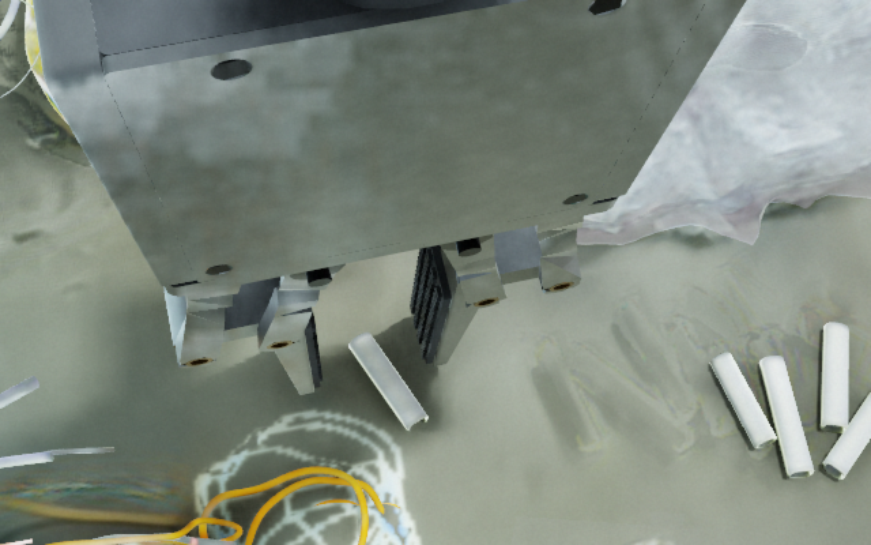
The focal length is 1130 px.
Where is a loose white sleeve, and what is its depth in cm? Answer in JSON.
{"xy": [391, 379], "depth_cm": 34.4}
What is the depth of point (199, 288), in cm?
19.1
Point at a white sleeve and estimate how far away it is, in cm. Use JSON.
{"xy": [859, 439], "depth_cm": 33.7}
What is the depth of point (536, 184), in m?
0.18
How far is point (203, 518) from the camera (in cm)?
31.1
